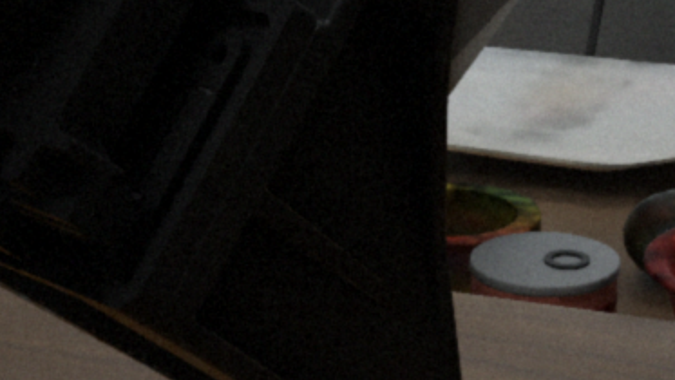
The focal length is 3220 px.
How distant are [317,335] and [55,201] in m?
0.057

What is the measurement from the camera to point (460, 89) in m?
1.805

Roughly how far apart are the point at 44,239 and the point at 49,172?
24 mm

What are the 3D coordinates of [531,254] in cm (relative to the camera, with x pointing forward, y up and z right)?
(137.3, -2.7, 8.3)

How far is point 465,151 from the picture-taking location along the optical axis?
167.2 centimetres

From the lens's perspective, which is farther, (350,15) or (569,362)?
(569,362)

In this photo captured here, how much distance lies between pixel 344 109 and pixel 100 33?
0.047 metres

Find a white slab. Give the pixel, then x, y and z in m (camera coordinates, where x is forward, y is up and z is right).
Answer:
(541, 104), at (1.800, 0.048, 0.114)

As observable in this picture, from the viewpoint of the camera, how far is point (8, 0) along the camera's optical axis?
45.7 centimetres

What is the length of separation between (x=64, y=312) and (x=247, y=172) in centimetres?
8.7

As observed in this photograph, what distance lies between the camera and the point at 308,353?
48.7 cm

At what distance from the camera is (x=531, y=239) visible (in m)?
1.392

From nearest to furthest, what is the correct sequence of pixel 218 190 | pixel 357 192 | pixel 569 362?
1. pixel 218 190
2. pixel 357 192
3. pixel 569 362

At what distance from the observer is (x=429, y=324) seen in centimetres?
50.0

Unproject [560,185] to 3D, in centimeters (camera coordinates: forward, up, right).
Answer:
(166.8, 0.2, 11.5)

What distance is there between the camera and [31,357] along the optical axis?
3.344ft

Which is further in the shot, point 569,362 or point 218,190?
point 569,362

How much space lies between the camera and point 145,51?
0.453 meters
